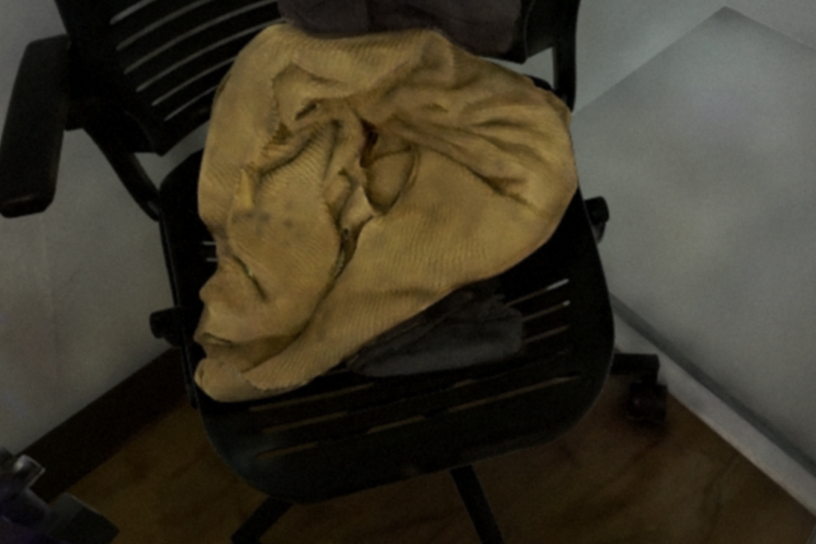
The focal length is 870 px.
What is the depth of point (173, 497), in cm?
129.0
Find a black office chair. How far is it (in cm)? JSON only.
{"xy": [58, 74], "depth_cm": 80.5}
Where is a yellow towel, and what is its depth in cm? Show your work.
Location: (416, 194)
Edge pixels: (198, 210), (560, 221)
Apparent span = sqrt((560 - 198)^2 + (221 - 210)^2) = 362 px
True span ≈ 39.3 cm
Depth = focal length * true span / apparent span = 870 * 39.3 / 362 = 94.5 cm
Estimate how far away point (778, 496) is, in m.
1.15
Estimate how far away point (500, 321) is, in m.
0.82
